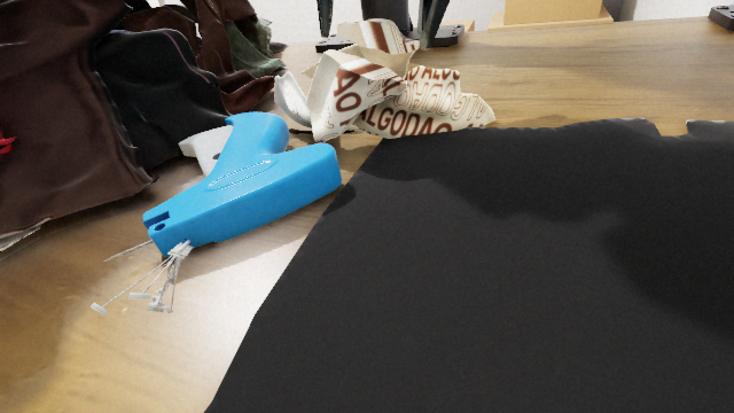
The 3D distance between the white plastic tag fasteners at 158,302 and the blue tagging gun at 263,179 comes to 0.075 meters.
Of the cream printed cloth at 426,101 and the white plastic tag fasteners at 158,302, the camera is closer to the white plastic tag fasteners.
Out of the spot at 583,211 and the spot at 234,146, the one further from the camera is the spot at 234,146.
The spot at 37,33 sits 0.250 meters from the camera.
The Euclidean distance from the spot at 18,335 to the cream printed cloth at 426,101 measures 0.242 meters.
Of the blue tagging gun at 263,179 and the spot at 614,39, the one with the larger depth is the spot at 614,39.
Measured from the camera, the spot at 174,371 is 0.135 meters away.
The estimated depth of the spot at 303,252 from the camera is 0.172 meters.
